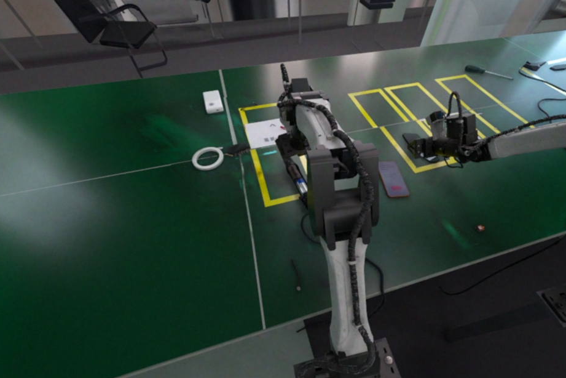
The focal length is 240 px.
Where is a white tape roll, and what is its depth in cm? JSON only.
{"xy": [202, 167], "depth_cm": 81.5}
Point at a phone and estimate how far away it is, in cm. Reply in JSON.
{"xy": [393, 174], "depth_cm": 81.7}
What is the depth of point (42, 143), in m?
0.886
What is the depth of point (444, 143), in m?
0.766
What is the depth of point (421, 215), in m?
0.731
